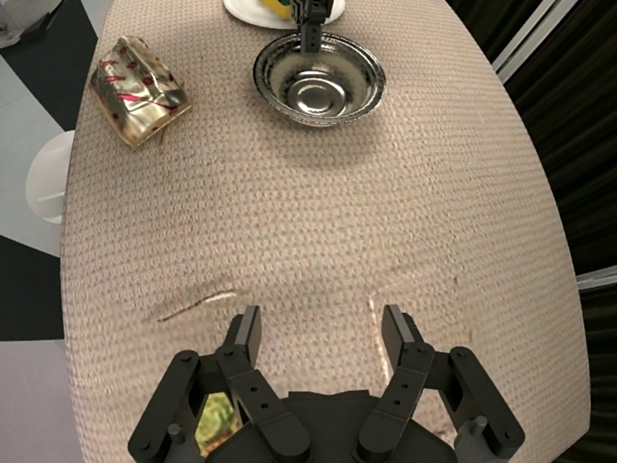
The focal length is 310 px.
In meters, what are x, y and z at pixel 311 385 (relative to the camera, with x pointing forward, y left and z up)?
(0.245, -0.002, -0.132)

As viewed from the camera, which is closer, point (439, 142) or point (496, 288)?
point (496, 288)

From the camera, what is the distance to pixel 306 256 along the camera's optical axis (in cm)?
27.5

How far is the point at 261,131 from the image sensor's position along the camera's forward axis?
11.91 inches

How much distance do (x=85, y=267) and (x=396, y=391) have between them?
0.922ft

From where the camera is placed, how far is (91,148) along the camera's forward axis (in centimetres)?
27.1

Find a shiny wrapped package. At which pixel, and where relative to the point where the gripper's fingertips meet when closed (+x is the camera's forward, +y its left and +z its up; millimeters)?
(154, 94), offset (87, 159, 185)

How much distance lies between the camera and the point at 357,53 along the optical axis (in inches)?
11.59

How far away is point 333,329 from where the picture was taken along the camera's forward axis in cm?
26.0

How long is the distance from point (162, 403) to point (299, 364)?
16.8 centimetres

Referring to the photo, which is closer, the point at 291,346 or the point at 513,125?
the point at 291,346

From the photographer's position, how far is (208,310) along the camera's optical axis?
251 millimetres

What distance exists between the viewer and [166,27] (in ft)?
1.091

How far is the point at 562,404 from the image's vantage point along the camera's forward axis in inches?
10.23

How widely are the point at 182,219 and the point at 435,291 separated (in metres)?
0.249

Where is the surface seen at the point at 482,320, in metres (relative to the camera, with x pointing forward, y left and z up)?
(0.280, -0.181, -0.092)

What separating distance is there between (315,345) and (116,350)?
0.179 meters

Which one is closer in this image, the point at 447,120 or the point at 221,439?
the point at 221,439
